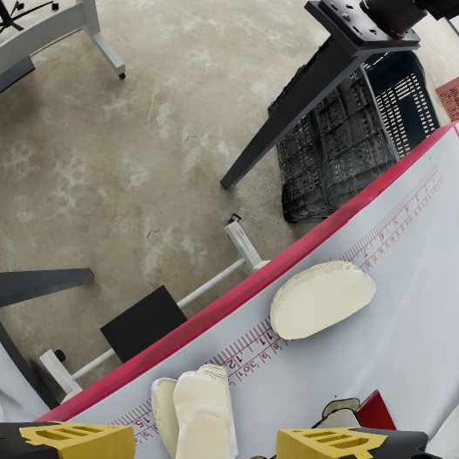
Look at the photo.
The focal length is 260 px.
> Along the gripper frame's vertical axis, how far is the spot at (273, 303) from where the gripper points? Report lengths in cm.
up: 6.3
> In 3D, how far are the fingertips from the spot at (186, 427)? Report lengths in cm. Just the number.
3.5
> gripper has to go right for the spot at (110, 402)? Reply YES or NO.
NO
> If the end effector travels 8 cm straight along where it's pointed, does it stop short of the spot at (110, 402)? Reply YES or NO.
NO
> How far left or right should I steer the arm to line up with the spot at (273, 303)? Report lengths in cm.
right: 4.2
